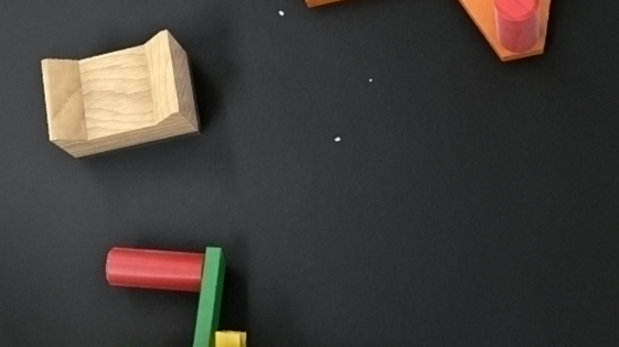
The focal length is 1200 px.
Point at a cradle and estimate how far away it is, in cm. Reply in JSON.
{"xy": [107, 110], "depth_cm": 50.3}
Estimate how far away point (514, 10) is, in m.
0.45
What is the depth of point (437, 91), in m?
0.49
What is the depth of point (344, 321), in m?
0.47
